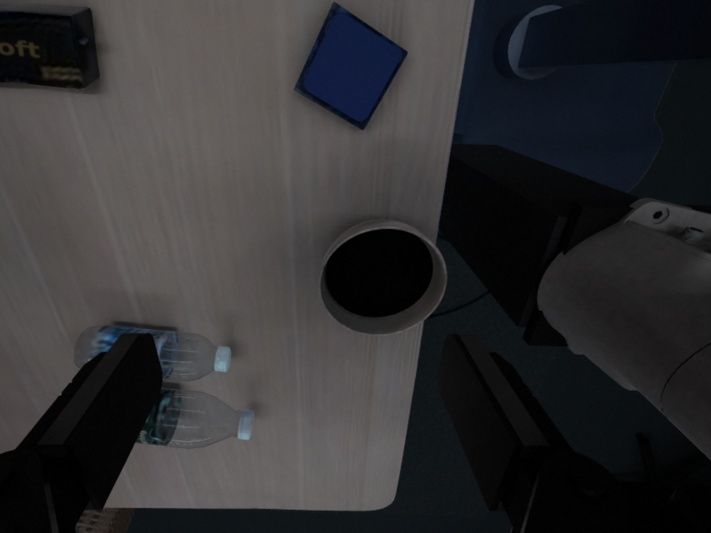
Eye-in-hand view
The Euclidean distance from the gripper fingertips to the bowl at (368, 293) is 253 millimeters.
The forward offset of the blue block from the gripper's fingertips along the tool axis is 210 millimeters.
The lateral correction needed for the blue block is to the right.
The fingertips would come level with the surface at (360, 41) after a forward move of 210 millimeters.
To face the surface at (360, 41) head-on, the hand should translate 39 millimeters to the right and 100 millimeters up.
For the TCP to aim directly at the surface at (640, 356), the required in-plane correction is 265 millimeters to the right and 119 millimeters down.
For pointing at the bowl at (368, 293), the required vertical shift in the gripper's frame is down.
